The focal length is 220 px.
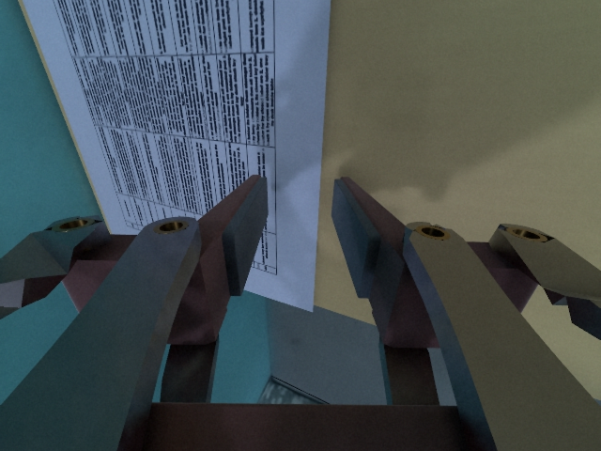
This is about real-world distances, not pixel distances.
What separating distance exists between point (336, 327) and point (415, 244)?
0.596 meters

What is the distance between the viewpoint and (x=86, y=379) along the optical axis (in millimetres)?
18

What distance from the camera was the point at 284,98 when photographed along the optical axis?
11.1 centimetres

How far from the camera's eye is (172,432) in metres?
0.019

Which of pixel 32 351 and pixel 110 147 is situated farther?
pixel 32 351

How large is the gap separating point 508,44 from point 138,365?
0.419 feet

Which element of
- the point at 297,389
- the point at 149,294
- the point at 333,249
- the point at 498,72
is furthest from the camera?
the point at 297,389

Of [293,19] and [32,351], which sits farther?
[32,351]

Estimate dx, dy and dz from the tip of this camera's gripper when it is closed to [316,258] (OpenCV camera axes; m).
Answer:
(0.011, 0.035, 0.034)

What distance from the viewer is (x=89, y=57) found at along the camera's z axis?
0.486 feet

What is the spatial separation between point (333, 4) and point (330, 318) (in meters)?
0.580

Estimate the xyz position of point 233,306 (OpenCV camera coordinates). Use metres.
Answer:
(-0.145, 0.176, 0.486)

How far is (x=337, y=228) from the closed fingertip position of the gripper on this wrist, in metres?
0.026

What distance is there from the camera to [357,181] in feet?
0.379

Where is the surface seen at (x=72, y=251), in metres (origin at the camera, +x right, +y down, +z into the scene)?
(-0.036, 0.004, 0.036)

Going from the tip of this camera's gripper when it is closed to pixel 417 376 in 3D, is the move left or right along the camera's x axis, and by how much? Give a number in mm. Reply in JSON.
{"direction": "right", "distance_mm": 24}

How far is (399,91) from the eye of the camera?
0.309ft

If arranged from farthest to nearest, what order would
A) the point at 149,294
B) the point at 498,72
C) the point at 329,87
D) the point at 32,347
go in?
1. the point at 32,347
2. the point at 329,87
3. the point at 498,72
4. the point at 149,294

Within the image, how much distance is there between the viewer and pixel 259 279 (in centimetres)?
16.9

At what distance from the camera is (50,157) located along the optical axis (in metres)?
0.188

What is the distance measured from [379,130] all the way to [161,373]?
430 mm

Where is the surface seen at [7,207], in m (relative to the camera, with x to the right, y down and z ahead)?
(-0.224, -0.014, 0.172)

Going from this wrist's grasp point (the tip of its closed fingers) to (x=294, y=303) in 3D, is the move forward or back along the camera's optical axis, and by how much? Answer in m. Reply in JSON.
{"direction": "forward", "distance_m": 0.055}

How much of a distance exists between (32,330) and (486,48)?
358mm

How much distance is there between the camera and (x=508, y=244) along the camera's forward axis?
4.2 cm

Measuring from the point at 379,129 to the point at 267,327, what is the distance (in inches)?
27.06
